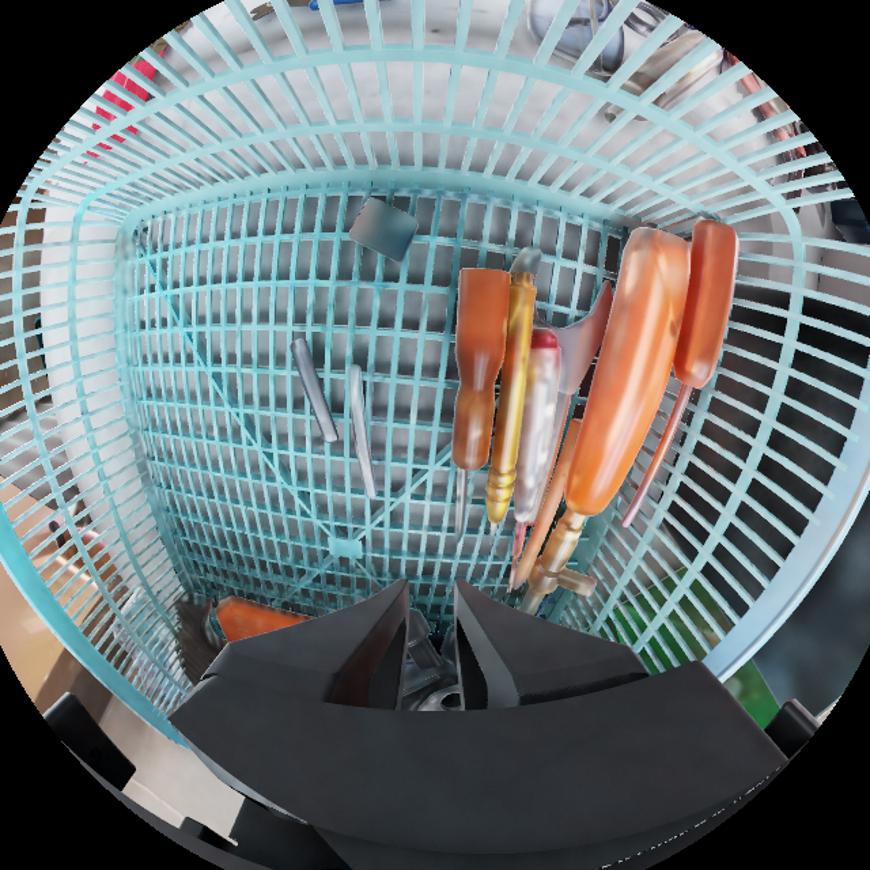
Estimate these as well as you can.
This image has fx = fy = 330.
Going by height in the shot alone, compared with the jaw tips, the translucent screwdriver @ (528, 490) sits higher.
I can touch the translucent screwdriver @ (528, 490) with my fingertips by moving 40 millimetres right, 29 millimetres up and 31 millimetres forward.
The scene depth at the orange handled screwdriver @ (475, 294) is 99 millimetres.
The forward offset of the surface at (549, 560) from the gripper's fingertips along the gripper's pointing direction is 40 millimetres.
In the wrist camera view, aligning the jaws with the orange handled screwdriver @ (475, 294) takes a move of 14 millimetres right and 100 millimetres up.
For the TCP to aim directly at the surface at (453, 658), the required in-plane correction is 12 millimetres right and 82 millimetres down.
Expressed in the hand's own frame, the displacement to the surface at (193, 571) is 172 millimetres left, 52 millimetres down and 70 millimetres forward.
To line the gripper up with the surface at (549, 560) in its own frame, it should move 57 millimetres right and 11 millimetres down.
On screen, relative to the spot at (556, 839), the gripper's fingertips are higher.
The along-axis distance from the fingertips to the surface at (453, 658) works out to 48 millimetres.
